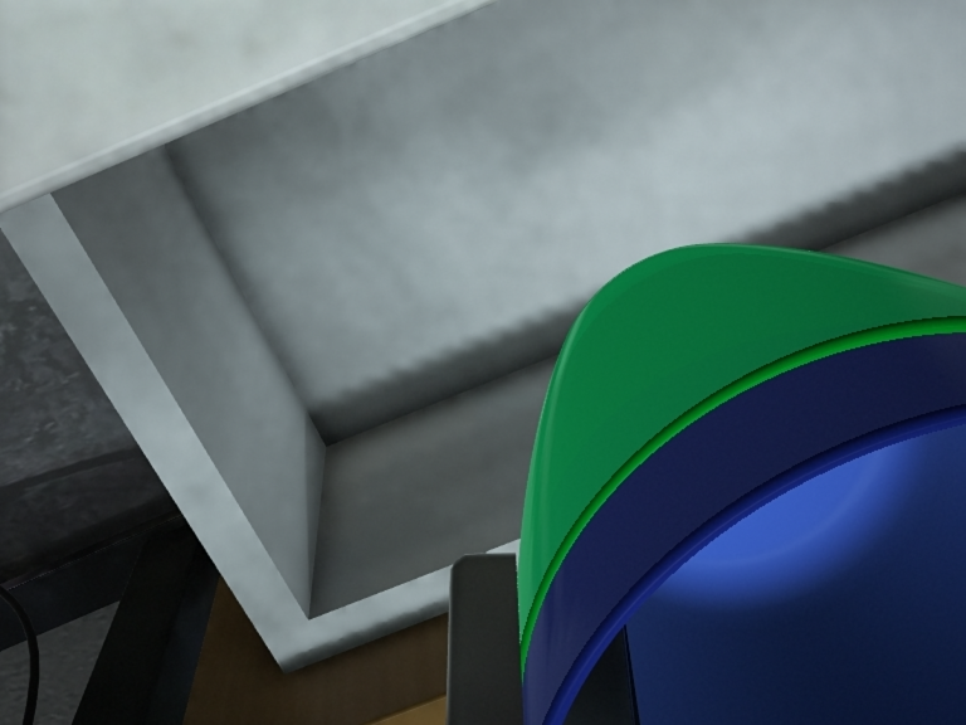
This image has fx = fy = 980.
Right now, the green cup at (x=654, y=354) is 30 millimeters from the gripper tips.
